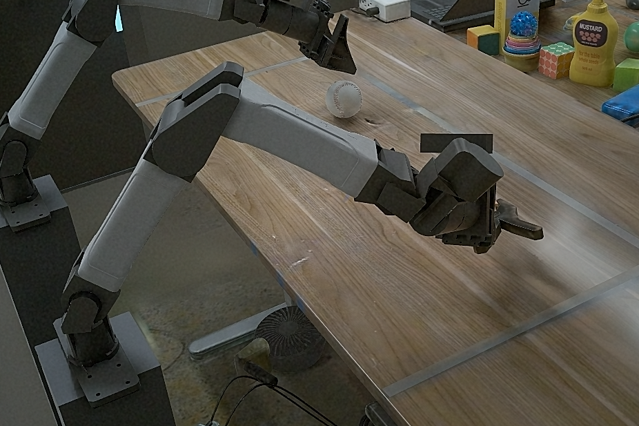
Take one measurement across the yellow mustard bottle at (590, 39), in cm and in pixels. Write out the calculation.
True size ≈ 8.7 cm
Endpoints: (573, 38), (616, 42)
Size in the image = √((616 - 573)² + (42 - 38)²) = 43 px
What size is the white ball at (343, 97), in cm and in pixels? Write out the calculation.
True size ≈ 7.3 cm
Endpoints: (343, 80), (343, 118)
Size in the image = 118 - 80 = 38 px
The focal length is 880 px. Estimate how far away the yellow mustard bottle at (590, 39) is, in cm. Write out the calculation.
Depth = focal length × true size / size in the image = 880 × 8.7 / 43 = 178.0 cm
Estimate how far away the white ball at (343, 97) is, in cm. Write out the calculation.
Depth = focal length × true size / size in the image = 880 × 7.3 / 38 = 169.1 cm
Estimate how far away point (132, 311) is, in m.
2.730
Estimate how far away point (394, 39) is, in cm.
208.1
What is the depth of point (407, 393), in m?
1.098
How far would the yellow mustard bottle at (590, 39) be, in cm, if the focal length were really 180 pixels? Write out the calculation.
Depth = focal length × true size / size in the image = 180 × 8.7 / 43 = 36.4 cm
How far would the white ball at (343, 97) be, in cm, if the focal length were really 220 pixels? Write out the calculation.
Depth = focal length × true size / size in the image = 220 × 7.3 / 38 = 42.3 cm
